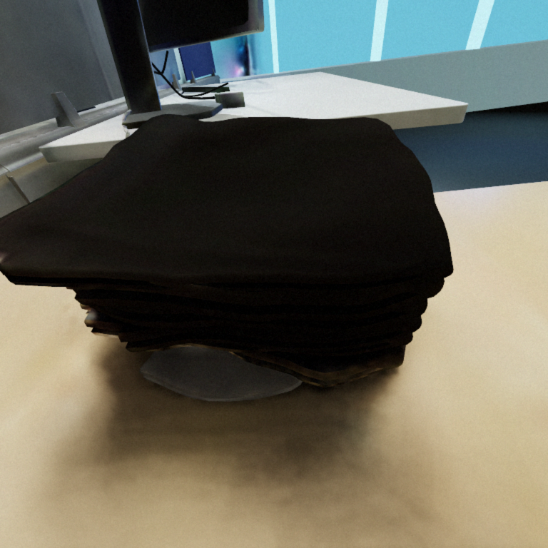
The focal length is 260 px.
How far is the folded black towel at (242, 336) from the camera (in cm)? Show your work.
Physical size ≈ 13.5 cm
Edge pixels: (119, 339), (411, 333)
Size in pixels = √((411 − 119)² + (339 − 333)²) = 292 px
Distance from the camera = focal length × physical size ÷ size in pixels = 260 × 13.5 ÷ 292 = 12.0 cm
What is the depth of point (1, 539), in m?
0.11
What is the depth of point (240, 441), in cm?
13.2
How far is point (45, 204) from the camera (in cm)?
10.7
